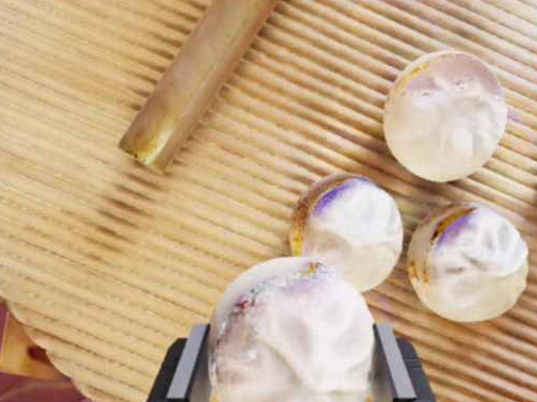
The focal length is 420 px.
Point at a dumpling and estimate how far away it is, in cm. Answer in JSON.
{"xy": [277, 332], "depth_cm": 12.7}
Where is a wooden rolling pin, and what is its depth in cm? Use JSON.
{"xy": [189, 93], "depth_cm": 21.6}
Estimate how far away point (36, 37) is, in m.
0.24
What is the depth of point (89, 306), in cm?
23.9
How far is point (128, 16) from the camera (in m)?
0.24
